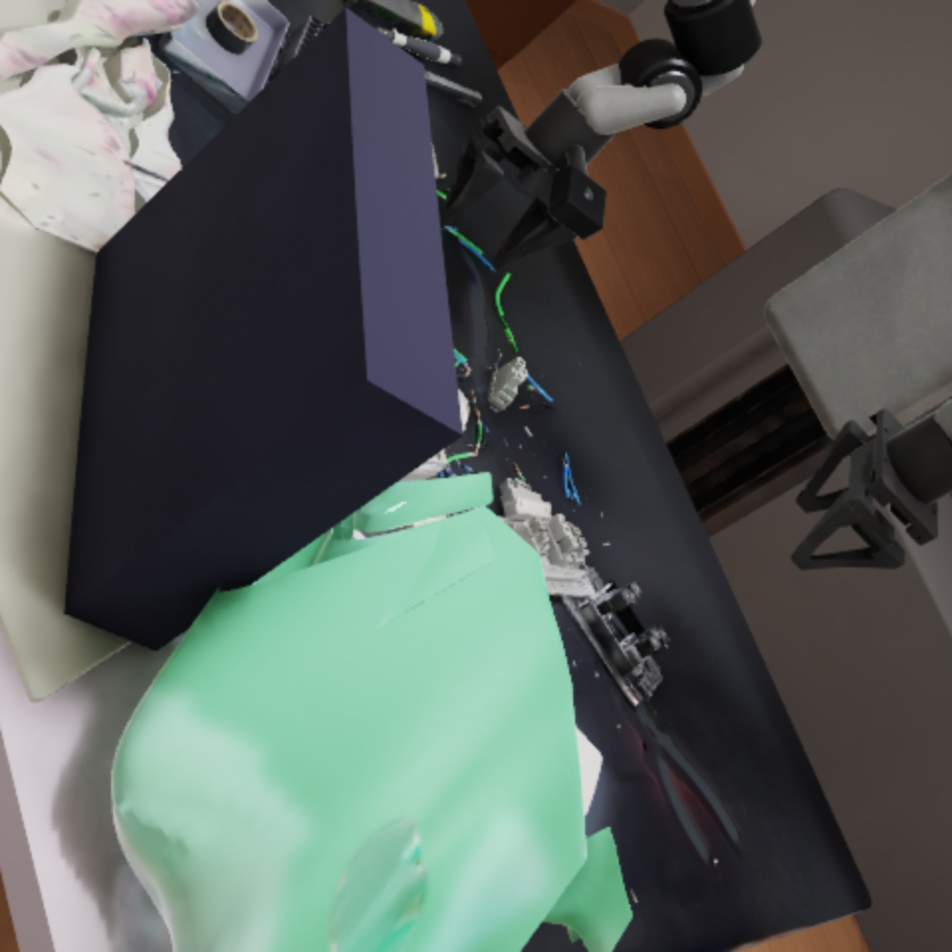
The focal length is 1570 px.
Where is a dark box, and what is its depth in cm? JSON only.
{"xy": [318, 308], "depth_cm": 82.1}
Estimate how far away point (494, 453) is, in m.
1.33
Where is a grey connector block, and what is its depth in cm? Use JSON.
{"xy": [498, 389], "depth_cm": 135.7}
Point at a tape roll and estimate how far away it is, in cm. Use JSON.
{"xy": [223, 8], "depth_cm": 136.8}
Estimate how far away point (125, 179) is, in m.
1.12
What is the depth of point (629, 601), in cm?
127.2
